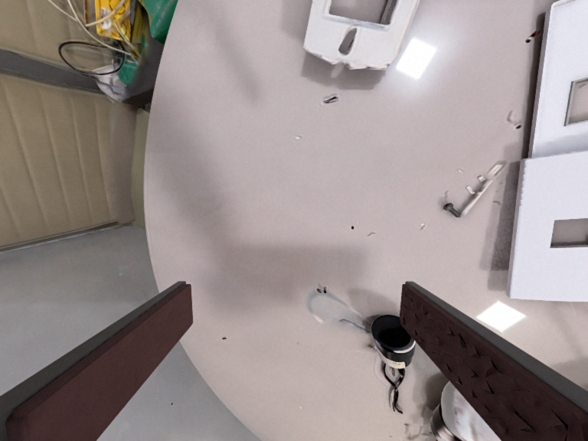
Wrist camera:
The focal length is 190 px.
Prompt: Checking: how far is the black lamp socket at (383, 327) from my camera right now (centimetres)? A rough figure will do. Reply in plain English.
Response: Somewhere near 23 centimetres.

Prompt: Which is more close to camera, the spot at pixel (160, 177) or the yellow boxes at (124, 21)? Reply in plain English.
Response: I'd say the spot at pixel (160, 177).

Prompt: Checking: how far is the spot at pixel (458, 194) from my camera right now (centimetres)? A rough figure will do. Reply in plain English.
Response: I'd say 17 centimetres.

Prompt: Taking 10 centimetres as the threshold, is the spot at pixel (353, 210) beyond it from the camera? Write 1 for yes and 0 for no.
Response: 1

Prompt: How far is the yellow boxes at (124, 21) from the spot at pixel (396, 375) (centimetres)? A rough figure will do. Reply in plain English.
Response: Estimated: 80 centimetres.

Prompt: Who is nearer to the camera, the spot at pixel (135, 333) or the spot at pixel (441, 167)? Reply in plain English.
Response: That's the spot at pixel (135, 333).

